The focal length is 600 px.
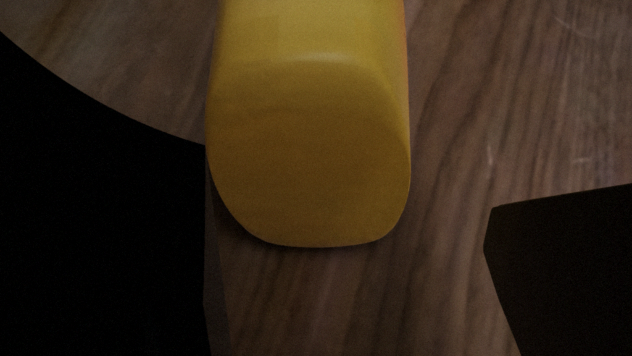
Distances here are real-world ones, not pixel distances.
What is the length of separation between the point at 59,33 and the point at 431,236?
0.17m

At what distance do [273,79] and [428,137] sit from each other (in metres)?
0.12

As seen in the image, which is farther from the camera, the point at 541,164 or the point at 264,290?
the point at 541,164

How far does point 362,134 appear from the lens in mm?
141

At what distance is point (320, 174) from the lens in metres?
0.16

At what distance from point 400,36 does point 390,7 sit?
1.0cm

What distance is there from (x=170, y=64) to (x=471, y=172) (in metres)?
0.12

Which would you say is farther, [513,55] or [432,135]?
[513,55]

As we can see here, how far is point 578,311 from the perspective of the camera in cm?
8.4

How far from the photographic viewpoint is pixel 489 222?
123 mm

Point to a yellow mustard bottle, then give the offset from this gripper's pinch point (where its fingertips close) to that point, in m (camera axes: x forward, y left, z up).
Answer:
[314, 167], offset (0.030, -0.001, 0.013)

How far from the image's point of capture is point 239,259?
7.94 inches

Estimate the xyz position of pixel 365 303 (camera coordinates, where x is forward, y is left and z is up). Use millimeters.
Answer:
(198, -16, -41)

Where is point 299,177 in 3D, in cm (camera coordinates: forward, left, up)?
(15.8, 0.4, 0.0)

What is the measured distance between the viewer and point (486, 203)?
22.0 cm

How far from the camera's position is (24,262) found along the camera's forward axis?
0.81 inches

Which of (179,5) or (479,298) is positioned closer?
(479,298)

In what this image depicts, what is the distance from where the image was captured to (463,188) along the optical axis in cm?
22.3
